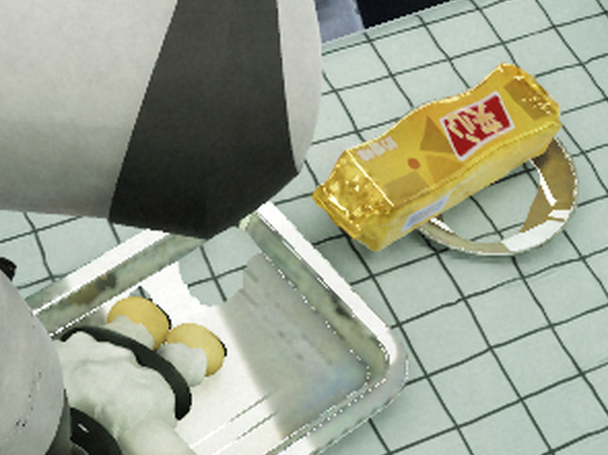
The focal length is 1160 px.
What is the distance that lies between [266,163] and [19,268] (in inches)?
16.13

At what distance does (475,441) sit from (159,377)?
0.630 ft

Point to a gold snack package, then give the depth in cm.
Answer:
(499, 128), 74.2 cm

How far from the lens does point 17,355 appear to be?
1.185 ft

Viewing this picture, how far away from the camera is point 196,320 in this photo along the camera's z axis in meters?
0.694

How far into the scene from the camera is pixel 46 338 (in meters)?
0.404

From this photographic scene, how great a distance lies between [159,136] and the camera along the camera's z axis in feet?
1.030

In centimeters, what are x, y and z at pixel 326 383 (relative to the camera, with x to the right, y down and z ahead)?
(1.3, 9.2, 67.8)

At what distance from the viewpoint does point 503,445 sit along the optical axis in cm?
66.7

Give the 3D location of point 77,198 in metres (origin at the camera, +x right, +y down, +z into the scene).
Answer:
(-0.066, -0.008, 0.336)

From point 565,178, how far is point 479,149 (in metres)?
0.085

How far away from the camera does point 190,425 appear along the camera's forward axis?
65.3cm

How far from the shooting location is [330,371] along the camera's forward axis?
2.242 ft

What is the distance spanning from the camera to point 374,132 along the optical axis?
2.617 feet
